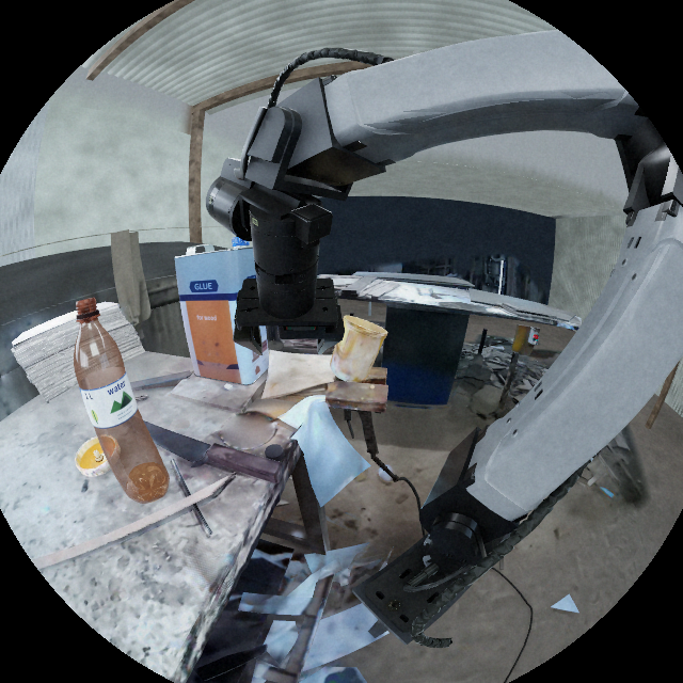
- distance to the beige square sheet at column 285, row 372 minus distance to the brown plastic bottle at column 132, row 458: 361 mm
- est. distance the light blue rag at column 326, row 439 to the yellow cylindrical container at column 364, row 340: 221 mm
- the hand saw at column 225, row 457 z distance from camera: 339 mm
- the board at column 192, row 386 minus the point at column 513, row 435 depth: 417 mm
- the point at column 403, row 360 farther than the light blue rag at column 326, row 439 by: 1323 mm
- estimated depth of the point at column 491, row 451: 131 mm
